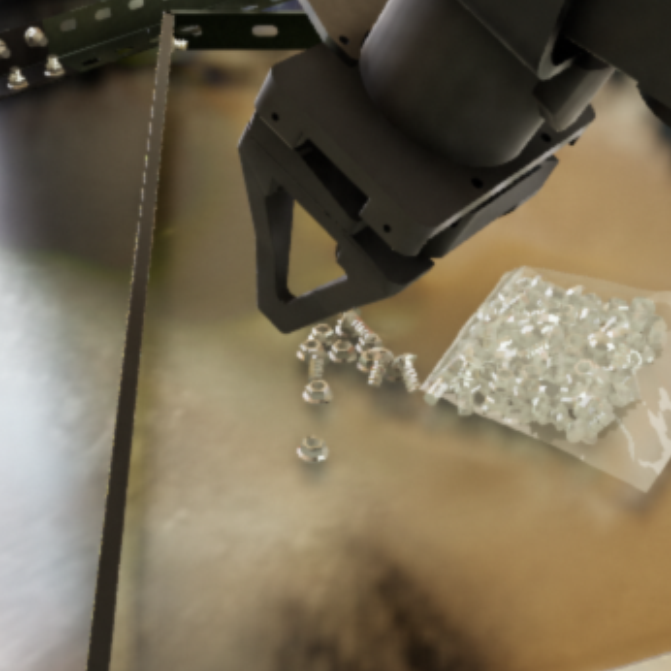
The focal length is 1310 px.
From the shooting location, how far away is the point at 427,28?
35.4cm

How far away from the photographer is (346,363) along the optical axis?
1.724ft

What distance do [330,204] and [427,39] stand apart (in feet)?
0.183

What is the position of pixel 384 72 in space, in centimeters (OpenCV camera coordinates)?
(1.4, -7.4, 37.1)

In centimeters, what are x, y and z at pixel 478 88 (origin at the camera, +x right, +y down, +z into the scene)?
(3.9, -6.7, 35.6)

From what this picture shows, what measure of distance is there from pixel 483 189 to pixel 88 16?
18.62 inches

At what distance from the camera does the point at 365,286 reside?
390 millimetres

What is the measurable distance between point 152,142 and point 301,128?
0.285 meters

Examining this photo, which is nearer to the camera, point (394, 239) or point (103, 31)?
point (394, 239)

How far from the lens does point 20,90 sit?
0.742m

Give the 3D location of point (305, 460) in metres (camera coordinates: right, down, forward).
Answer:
(-0.011, 0.045, 0.474)

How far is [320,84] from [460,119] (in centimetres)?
4.1

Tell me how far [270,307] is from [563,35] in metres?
0.146

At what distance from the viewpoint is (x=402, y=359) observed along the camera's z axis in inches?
19.90

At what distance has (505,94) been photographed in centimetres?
35.7

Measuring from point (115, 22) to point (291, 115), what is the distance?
468 mm

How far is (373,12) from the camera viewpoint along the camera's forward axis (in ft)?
1.301

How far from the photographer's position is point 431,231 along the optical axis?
1.175 feet

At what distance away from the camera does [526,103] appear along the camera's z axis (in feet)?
1.186
